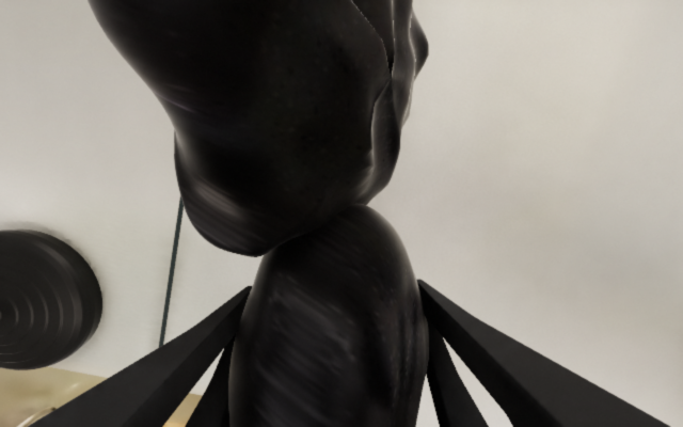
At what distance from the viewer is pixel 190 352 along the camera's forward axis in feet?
0.206

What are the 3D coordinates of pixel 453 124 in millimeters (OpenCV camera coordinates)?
(85, -68, 192)

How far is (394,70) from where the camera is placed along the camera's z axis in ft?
0.240

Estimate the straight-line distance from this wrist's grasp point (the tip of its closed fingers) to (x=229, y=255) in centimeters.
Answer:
12.7

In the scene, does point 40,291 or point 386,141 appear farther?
point 40,291

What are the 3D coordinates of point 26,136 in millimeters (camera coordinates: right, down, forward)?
(-235, -58, 187)

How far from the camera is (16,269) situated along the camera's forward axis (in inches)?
7.08

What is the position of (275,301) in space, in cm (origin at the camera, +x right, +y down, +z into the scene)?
(-1.9, 2.5, 7.2)

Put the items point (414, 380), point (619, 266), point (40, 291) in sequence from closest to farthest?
point (414, 380) → point (40, 291) → point (619, 266)

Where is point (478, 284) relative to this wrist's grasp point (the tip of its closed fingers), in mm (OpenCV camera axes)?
(118, 24, 100)

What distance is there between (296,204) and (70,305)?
0.775ft

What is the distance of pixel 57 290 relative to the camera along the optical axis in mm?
185

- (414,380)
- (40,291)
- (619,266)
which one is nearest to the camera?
(414,380)

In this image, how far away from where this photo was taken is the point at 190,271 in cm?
20.5

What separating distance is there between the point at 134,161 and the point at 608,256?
1.272ft

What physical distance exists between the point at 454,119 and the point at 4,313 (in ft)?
1.167

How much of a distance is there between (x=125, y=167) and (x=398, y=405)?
0.773ft

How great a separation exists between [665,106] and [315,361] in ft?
1.014

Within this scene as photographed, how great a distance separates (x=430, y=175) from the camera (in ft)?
0.646

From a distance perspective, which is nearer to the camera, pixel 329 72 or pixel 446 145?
pixel 329 72

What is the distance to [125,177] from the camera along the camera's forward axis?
0.633 feet

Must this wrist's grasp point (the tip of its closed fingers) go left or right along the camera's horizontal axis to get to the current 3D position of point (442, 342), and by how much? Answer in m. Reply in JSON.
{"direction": "right", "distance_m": 0.041}

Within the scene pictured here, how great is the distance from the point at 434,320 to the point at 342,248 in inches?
1.69

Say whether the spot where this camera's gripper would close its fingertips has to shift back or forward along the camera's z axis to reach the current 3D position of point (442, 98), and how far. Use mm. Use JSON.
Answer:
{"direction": "forward", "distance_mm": 78}

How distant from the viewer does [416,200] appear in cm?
20.0

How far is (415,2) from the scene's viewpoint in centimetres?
17.9
